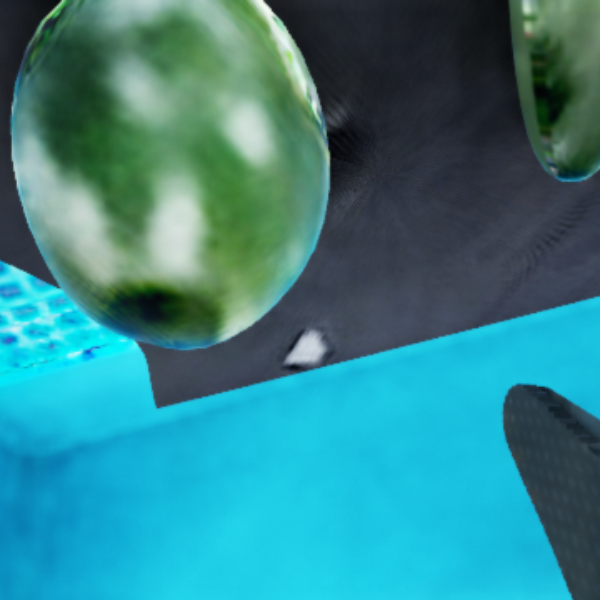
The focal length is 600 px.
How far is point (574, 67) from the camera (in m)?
0.121
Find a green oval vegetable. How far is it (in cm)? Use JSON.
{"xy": [125, 95], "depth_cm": 9.3}
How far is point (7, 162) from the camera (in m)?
0.144
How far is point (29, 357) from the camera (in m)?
0.197
